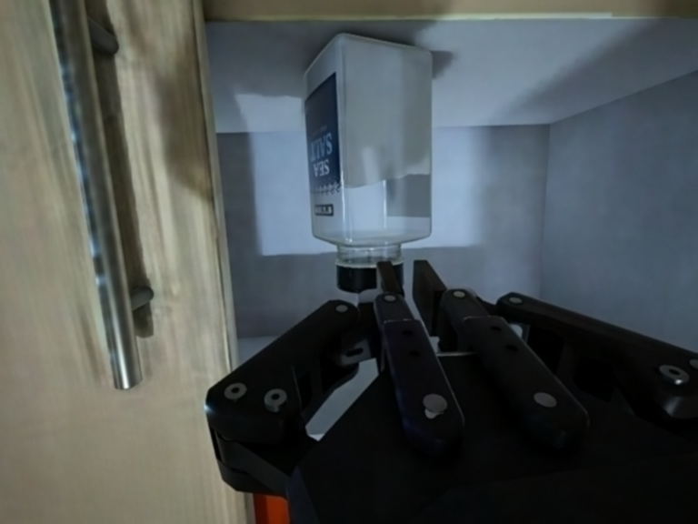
The front-to-back separation from the small white container at (373,126) back to pixel (633,317) is 0.15 metres.
The front-to-back separation from pixel (294,387) back to pixel (168,196) is 0.10 metres.
The front-to-back separation from pixel (83,331) back to pixel (638,75) is 0.11 metres.
Pixel (140,71) lies at roughly 0.17 metres from the camera.
Along the camera's viewing axis, pixel (17,50) is 0.16 metres out.
